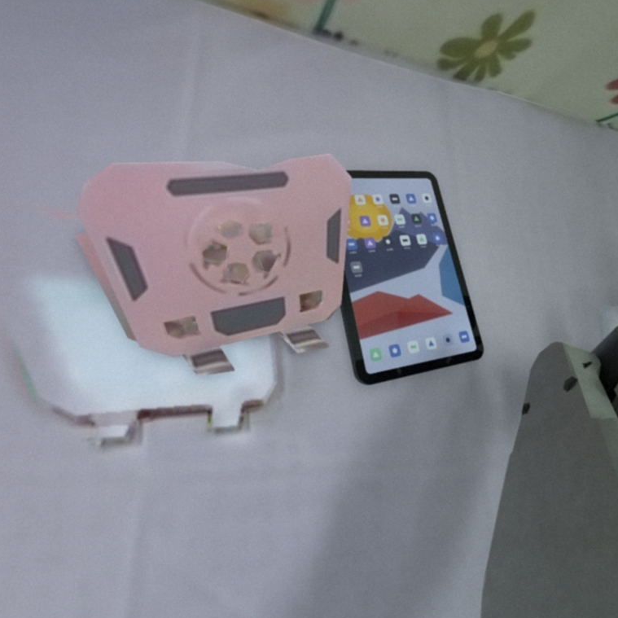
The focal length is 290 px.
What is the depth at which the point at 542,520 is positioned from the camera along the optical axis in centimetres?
10.8

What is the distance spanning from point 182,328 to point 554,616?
8.89 inches

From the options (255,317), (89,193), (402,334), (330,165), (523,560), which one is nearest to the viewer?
(523,560)

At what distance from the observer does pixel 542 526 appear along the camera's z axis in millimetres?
107

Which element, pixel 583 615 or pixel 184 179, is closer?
pixel 583 615

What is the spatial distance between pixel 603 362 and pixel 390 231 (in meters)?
0.186

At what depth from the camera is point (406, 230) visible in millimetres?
285

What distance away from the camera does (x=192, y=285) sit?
7.10 inches

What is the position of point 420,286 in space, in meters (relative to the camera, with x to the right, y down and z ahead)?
(0.108, -0.022, 0.276)

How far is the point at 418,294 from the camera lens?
273mm

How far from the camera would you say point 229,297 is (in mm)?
194

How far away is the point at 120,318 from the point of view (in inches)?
8.03

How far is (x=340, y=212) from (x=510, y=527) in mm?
185

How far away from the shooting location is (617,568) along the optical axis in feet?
0.253

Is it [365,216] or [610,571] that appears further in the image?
[365,216]

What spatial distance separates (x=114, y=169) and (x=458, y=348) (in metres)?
0.291

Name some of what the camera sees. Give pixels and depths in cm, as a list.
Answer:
- pink tablet stand (146, 247): 15.9 cm
- small tablet (409, 320): 26.4 cm

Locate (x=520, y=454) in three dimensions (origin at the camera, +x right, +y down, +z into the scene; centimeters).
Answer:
(10.2, 7.0, 13.7)
